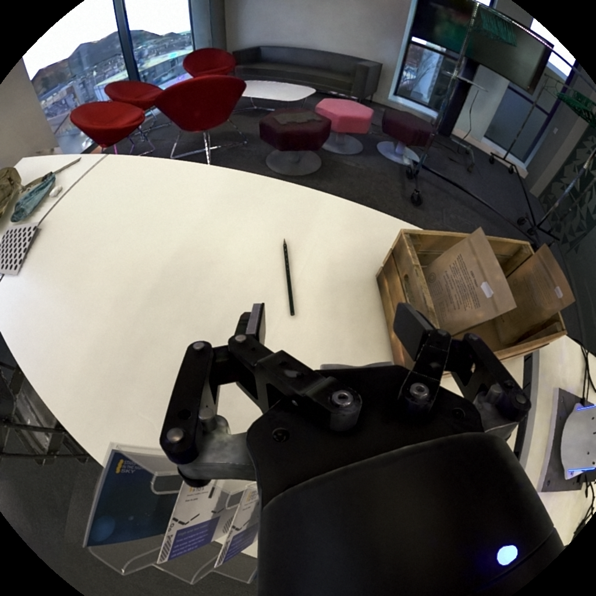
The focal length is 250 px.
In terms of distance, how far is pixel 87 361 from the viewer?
36.3 centimetres

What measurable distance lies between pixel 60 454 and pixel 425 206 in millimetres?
2547

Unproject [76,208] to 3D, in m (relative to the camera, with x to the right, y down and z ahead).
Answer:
(-0.717, -0.291, 0.558)

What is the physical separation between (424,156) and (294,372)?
77.99 inches

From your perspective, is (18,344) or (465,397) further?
(18,344)

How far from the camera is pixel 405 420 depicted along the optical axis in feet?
0.23

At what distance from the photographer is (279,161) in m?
1.81

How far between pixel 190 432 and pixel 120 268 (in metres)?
0.55

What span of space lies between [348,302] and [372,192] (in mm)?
1547

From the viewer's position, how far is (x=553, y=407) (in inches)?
12.93

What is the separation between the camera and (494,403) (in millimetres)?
76

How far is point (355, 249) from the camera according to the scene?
50.6cm

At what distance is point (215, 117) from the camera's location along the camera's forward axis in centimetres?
147.3

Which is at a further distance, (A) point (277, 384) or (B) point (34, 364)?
(B) point (34, 364)

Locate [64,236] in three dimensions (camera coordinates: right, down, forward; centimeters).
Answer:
(-69.2, -18.4, 50.4)

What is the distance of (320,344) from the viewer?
412mm

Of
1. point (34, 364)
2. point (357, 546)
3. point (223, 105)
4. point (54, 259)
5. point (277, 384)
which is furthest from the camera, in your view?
point (223, 105)
